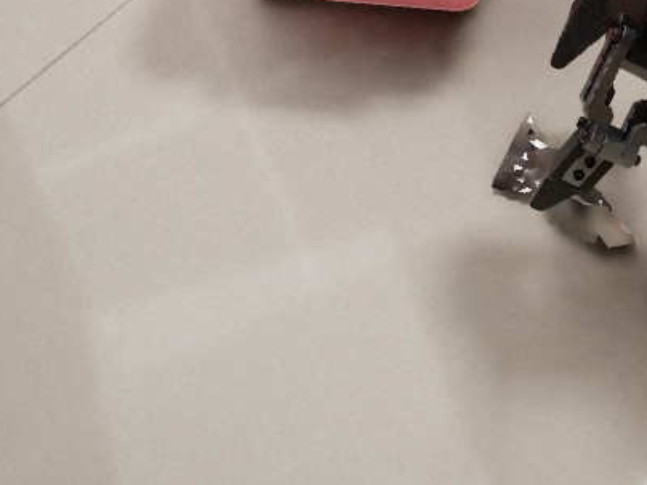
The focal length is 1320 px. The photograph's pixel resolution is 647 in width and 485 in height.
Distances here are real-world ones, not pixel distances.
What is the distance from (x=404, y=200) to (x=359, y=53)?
0.116m

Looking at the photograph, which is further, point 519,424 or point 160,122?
point 160,122

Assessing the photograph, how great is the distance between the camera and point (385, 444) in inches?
24.25

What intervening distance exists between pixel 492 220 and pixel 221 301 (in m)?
0.147

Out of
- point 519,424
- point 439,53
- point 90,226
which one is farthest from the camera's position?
point 439,53

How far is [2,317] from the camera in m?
0.689

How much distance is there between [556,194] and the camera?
61.4 cm

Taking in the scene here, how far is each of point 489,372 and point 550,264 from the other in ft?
0.231

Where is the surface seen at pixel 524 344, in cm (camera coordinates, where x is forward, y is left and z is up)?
(63.9, -9.8, -5.0)

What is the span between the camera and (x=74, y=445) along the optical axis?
637 mm

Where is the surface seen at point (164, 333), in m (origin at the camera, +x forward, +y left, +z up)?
(0.670, 0.080, -0.046)

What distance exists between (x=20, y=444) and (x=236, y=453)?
0.347 ft

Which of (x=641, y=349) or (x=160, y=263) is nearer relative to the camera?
(x=641, y=349)

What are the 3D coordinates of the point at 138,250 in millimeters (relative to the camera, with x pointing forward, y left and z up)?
(705, 98, -4)

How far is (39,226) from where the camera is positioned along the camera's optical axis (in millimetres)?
723

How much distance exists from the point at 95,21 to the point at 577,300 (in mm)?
355

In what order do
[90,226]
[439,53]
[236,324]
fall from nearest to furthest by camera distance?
1. [236,324]
2. [90,226]
3. [439,53]

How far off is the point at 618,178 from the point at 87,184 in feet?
0.954

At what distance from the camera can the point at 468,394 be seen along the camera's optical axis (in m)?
0.626

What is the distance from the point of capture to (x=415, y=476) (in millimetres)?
604

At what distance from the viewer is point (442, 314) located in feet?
2.151

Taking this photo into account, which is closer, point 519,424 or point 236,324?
point 519,424

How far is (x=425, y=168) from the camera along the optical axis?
71.4 cm
